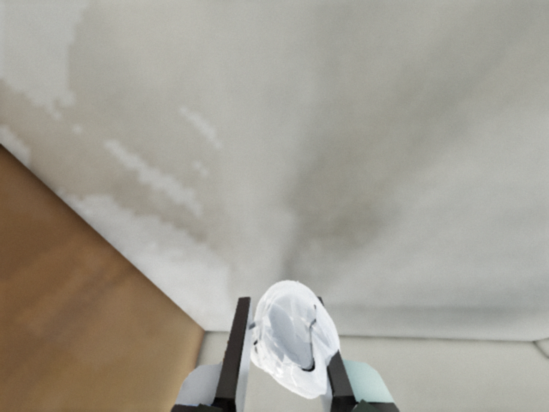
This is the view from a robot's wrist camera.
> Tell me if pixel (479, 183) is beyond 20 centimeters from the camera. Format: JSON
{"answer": false}
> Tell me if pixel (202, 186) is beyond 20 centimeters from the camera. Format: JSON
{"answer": false}
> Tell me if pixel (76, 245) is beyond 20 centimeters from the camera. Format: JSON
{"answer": false}
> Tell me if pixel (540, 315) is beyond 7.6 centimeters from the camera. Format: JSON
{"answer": true}
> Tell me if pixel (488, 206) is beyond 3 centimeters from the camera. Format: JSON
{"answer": true}
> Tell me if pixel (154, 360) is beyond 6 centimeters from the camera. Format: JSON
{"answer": true}
